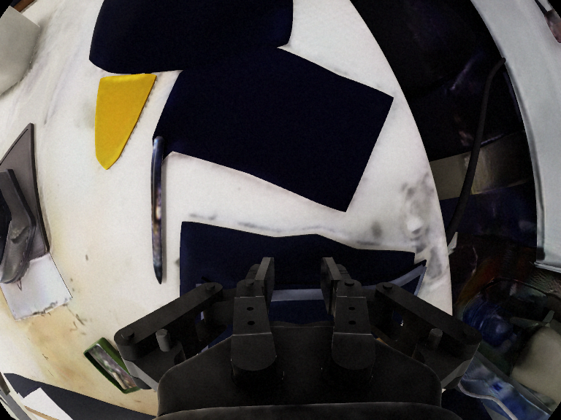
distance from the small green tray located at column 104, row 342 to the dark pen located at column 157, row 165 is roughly 24 cm
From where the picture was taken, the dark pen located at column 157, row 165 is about 18 cm away.
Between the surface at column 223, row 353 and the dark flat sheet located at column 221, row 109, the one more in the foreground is the surface at column 223, row 353.
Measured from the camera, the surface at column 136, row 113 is 18 cm away.
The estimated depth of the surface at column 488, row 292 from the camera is 113 cm.
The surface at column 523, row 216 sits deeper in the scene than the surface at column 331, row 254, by 28 cm.
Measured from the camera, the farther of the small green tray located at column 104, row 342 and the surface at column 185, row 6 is the small green tray located at column 104, row 342.
